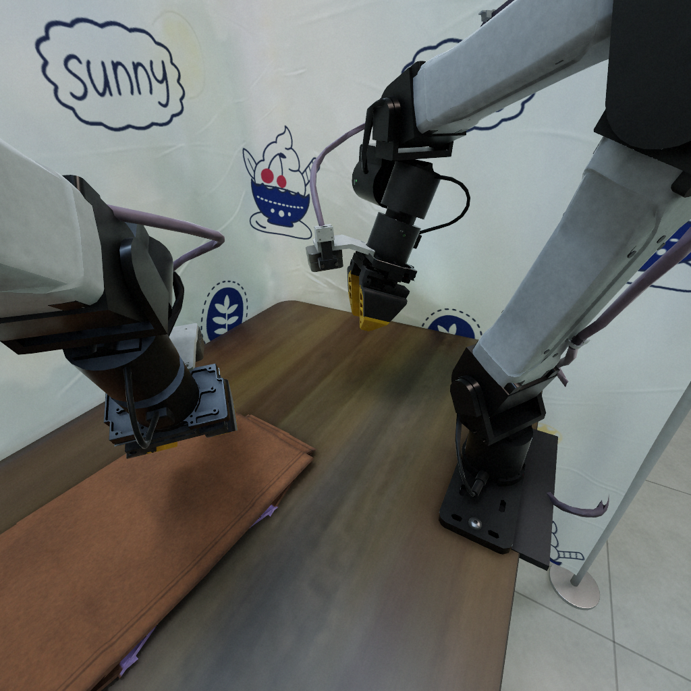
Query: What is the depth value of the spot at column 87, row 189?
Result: About 152 mm.
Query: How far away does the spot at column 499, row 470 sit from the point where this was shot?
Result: About 363 mm.
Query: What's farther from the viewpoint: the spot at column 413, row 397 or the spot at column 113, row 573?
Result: The spot at column 413, row 397.
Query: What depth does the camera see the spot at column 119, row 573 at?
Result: About 309 mm.
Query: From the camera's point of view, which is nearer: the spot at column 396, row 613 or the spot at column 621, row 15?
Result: The spot at column 621, row 15.
